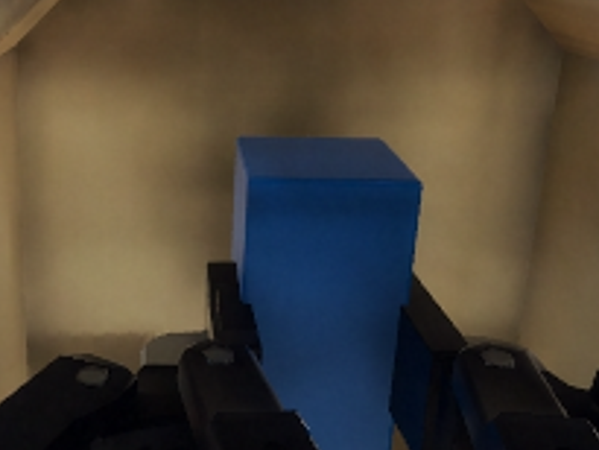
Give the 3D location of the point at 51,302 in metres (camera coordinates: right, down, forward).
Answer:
(-0.061, 0.019, 0.199)

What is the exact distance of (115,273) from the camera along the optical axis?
7.85 inches

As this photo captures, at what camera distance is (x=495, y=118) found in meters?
0.20

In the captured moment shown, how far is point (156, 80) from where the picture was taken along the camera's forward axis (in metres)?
0.19

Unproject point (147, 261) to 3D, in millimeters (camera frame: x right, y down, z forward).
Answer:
(-37, 9, 200)

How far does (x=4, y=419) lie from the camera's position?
0.10 metres

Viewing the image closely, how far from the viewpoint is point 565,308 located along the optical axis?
7.81 inches

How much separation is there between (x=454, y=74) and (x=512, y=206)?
0.04 meters

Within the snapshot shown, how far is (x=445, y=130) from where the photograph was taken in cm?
20.2

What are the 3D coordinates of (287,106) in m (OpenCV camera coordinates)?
(-0.003, -0.027, 0.194)

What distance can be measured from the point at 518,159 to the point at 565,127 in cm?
1.3

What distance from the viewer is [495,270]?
8.47 inches

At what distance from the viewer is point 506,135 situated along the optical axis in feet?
0.67

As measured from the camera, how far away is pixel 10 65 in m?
0.17
